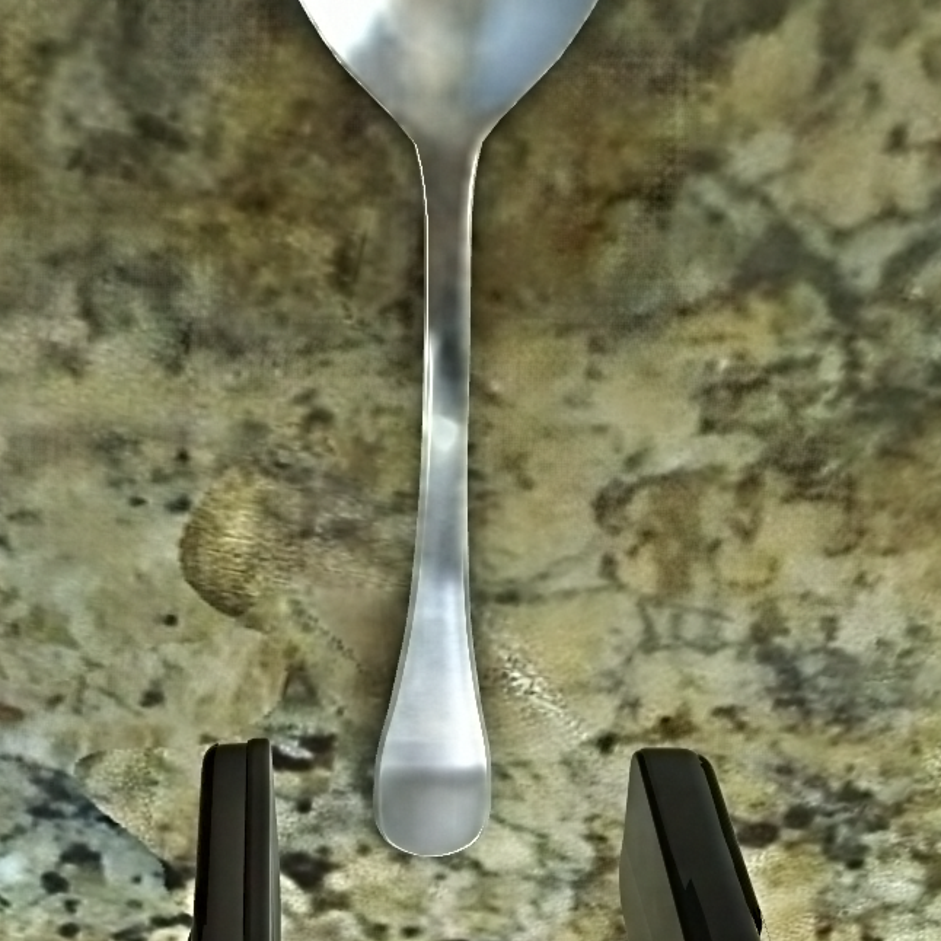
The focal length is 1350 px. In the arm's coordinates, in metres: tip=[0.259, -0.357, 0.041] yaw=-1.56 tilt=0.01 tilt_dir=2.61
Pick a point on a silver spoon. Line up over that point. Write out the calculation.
Silver spoon: pixel (469, 58)
Going straight down, the gripper lands at: (432, 522)
Error right in the picture ≈ 0.003 m
Error up in the picture ≈ 0.059 m
Picture right, in the arm's axes = (cos(yaw), sin(yaw)) = (cos(-1.56), sin(-1.56)) = (0.011, -1.000)
Picture up, in the arm's axes = (-sin(yaw), cos(yaw)) = (1.000, 0.011)
Move = error right · picture right + error up · picture up = 0.003 · (0.011, -1.000) + 0.059 · (1.000, 0.011) = (0.059, -0.002) m
New position = tip + move = (0.259, -0.357) + (0.059, -0.002) = (0.318, -0.359) m
Length of the move = √(0.059² + (-0.002)²) = 0.059 m
Lined up already (within 0.02 m)? 0.059 ≥ 0.02, so no
